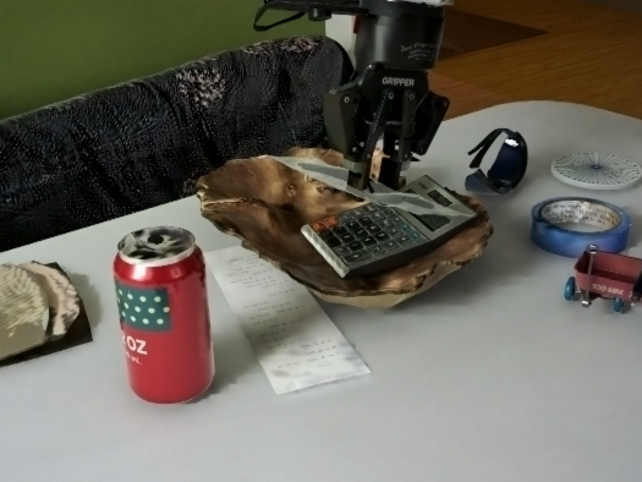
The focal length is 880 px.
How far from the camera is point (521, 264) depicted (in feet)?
2.775

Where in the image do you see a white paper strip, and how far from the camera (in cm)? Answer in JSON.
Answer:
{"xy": [283, 317], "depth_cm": 76.4}

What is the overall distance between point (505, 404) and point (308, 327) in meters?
0.182

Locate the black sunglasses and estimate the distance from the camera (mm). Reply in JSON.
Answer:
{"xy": [495, 177], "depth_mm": 1014}

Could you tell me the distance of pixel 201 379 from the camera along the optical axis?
0.655 meters

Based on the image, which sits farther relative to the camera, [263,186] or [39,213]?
[39,213]

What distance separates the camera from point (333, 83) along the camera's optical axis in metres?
1.538

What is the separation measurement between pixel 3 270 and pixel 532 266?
1.643 feet

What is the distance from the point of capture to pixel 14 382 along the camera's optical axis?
68.8cm

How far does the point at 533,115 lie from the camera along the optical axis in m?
1.240

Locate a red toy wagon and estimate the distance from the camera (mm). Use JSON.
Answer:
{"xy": [592, 284], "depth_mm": 740}

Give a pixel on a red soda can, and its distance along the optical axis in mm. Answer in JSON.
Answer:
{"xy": [177, 316], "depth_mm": 620}

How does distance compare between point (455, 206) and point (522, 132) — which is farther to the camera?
point (522, 132)

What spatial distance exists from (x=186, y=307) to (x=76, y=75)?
97.7 cm

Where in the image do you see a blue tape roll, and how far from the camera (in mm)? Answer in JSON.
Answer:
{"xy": [544, 236], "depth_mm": 865}

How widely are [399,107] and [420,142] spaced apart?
47 mm

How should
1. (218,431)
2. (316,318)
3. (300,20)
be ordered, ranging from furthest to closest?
(300,20), (316,318), (218,431)

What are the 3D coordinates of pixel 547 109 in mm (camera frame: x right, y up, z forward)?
(322, 187, 1263)

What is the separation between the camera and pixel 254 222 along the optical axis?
2.779 ft

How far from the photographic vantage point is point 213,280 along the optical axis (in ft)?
2.720

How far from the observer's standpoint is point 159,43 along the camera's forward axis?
5.107 feet

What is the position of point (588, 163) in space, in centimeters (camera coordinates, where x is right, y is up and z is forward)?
(31.8, 9.2, 105.3)
